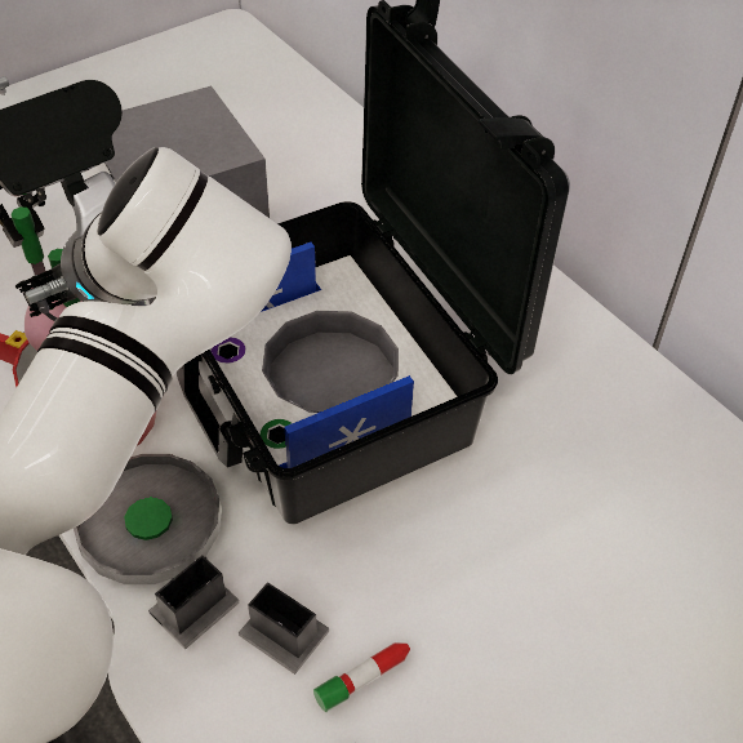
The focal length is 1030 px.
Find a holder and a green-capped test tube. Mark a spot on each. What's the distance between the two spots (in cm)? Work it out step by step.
Holder: at (176, 604), depth ≈ 84.8 cm
Green-capped test tube: at (348, 685), depth ≈ 80.1 cm
Difference across the image ≈ 15.3 cm
Depth difference = 84.8 - 80.1 = 4.7 cm
Distance = sqrt(difference across the image^2 + depth difference^2) = sqrt(15.3^2 + 4.7^2) = 16.0 cm
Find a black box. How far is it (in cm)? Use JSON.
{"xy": [461, 208], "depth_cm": 92.4}
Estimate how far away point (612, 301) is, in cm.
110.0
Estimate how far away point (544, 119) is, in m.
1.05
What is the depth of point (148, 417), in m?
0.47
